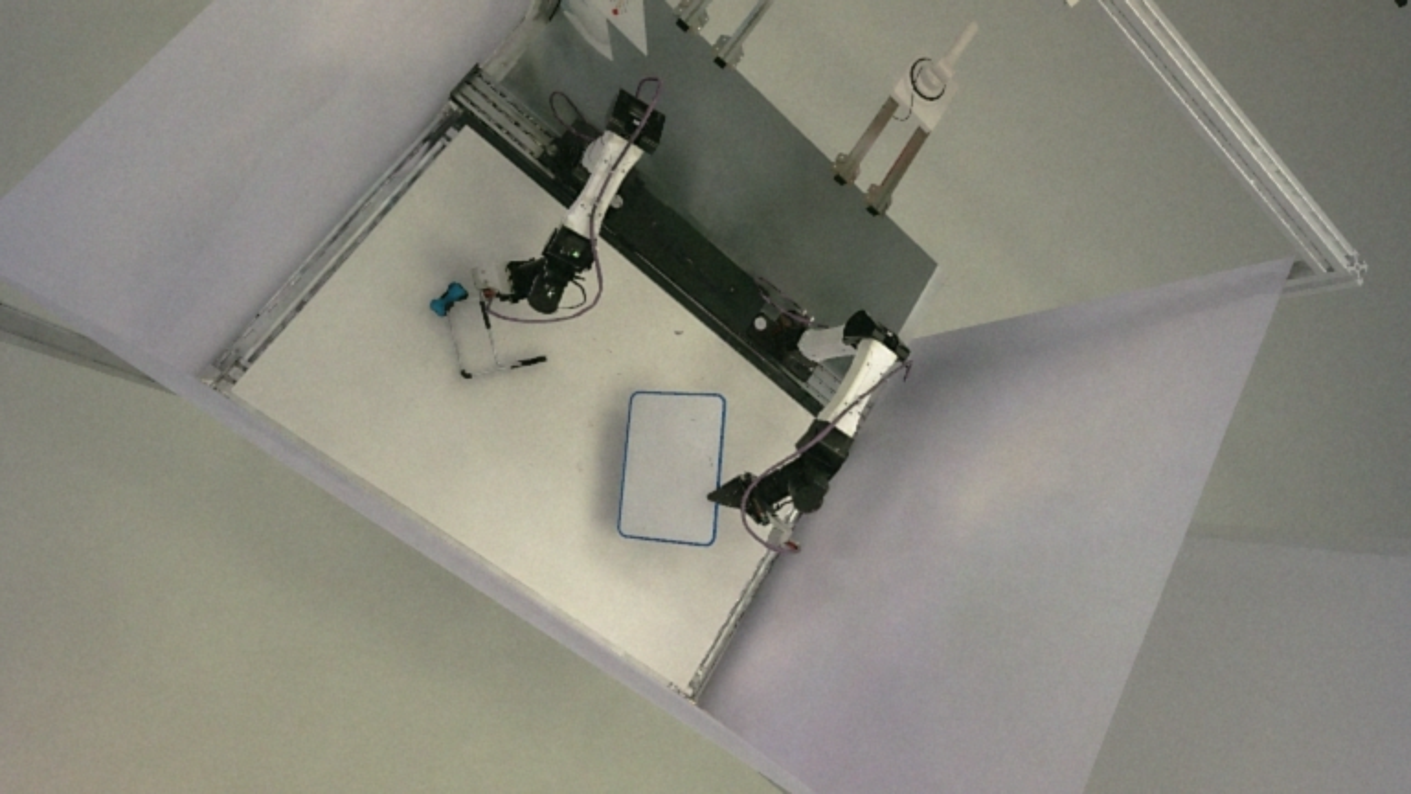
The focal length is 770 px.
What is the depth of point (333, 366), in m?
1.482
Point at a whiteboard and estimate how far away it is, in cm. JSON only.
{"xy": [654, 510], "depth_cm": 155.2}
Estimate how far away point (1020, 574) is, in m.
1.247
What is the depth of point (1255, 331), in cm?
118.1
